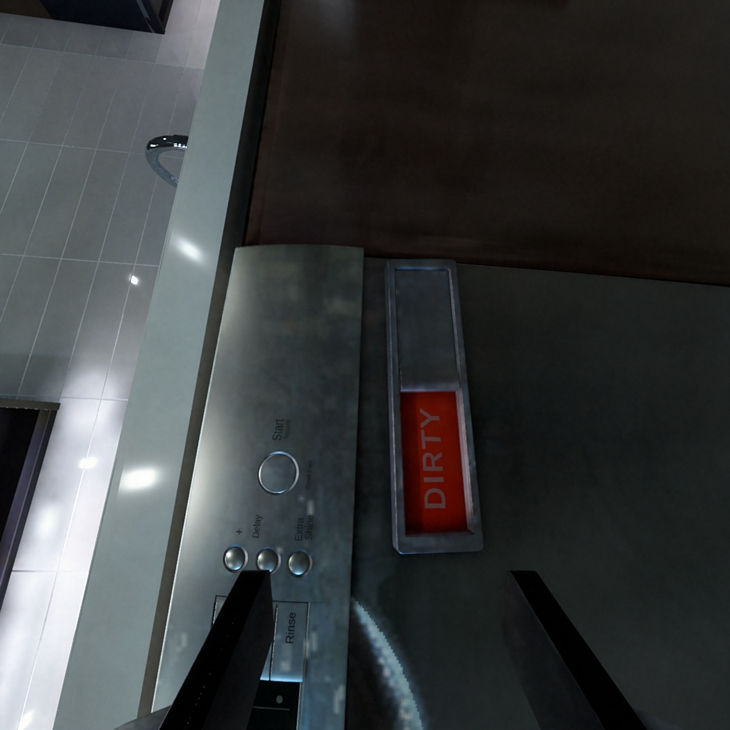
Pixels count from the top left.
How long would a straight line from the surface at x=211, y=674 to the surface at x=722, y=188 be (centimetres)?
roughly 49.5 centimetres
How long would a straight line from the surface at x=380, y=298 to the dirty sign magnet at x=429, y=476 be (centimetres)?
roughly 12.1 centimetres
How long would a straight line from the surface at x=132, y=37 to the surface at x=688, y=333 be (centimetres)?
roughly 181.1 centimetres
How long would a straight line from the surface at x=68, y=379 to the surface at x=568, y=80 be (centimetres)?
roughly 115.8 centimetres
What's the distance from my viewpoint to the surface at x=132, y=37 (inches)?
roughly 39.8 inches
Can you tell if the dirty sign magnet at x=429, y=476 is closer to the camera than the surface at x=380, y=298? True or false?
true
